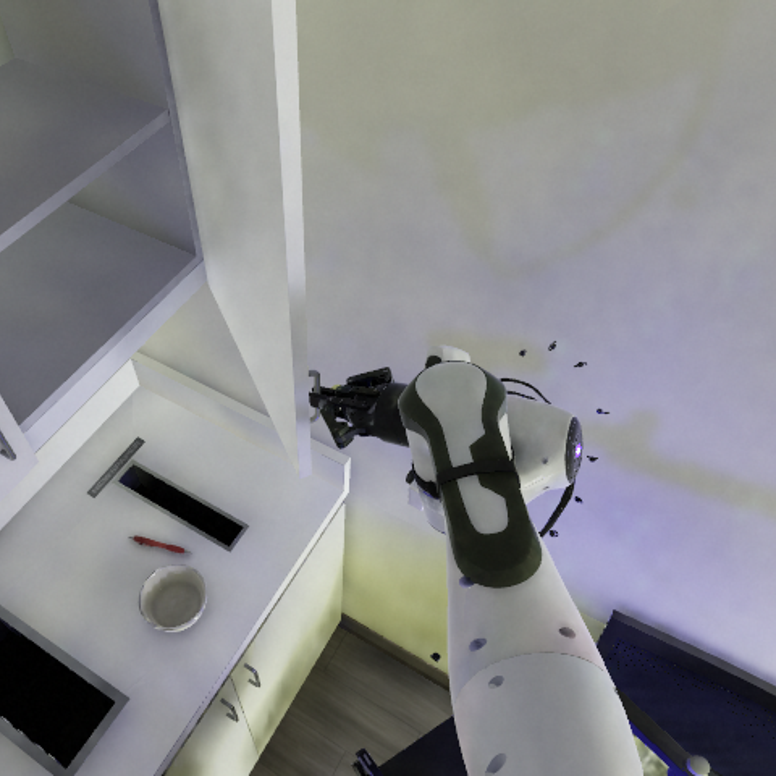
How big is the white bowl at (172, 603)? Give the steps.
True span ≈ 13.2 cm
Edges: (172, 564), (172, 632)
Span in pixels = 632 − 564 = 68 px
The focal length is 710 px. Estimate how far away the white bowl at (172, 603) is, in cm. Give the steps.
Depth = focal length × true span ÷ span in pixels = 710 × 13.2 ÷ 68 = 137.8 cm
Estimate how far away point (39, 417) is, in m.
1.033
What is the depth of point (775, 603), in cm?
108.5
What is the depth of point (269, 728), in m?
1.876
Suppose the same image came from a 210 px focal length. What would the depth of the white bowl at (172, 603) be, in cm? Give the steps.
Depth = focal length × true span ÷ span in pixels = 210 × 13.2 ÷ 68 = 40.8 cm
